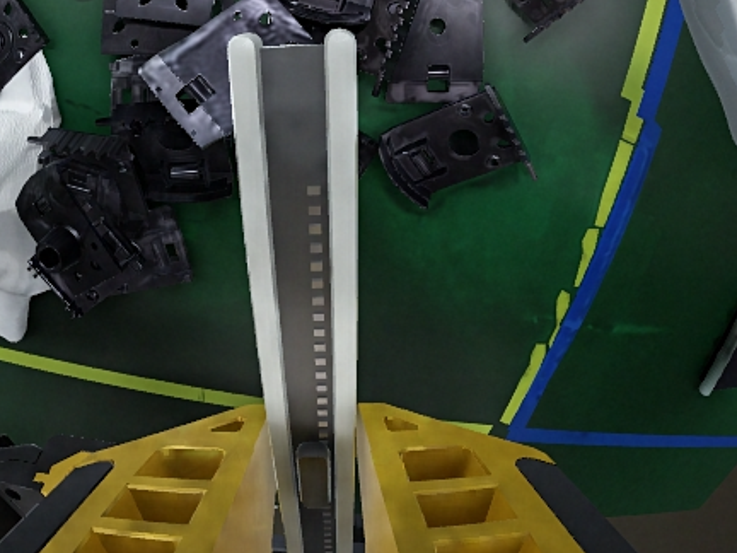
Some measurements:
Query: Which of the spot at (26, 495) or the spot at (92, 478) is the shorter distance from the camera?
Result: The spot at (92, 478)
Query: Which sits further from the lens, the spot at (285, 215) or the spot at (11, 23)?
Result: The spot at (11, 23)
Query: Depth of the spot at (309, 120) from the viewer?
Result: 2.4 inches
